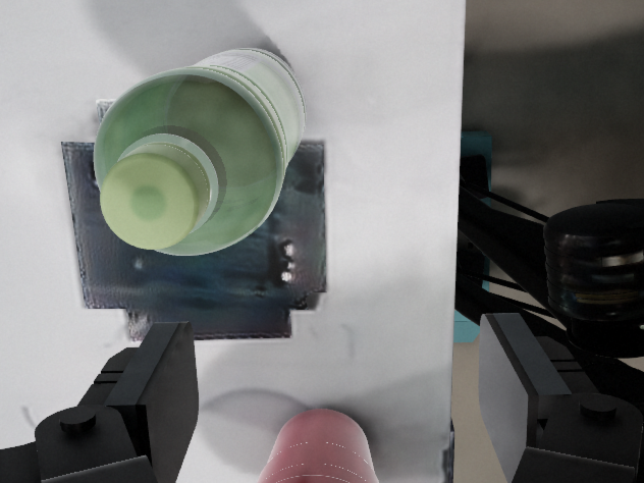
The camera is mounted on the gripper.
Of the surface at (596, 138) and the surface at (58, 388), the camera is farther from the surface at (596, 138).
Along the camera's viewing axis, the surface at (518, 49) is 45.1 inches out.
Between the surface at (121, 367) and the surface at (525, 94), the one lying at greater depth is the surface at (525, 94).
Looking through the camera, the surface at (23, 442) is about 19.6 inches away.
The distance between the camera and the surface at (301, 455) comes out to 16.4 inches.
